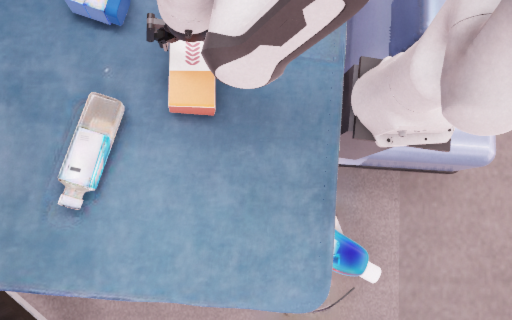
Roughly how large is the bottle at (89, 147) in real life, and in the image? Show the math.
Physical size ≈ 18.4 cm
Edges: (71, 196), (109, 97)
Size in the image = sqrt((109 - 71)^2 + (196 - 97)^2) = 106 px
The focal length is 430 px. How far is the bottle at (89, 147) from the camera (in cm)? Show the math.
Depth = focal length * physical size / size in the image = 430 * 18.4 / 106 = 74.6 cm
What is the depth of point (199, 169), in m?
0.812
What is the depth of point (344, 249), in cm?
142.5
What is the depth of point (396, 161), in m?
1.288
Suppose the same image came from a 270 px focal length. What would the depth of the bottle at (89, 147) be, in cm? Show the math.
Depth = focal length * physical size / size in the image = 270 * 18.4 / 106 = 46.9 cm
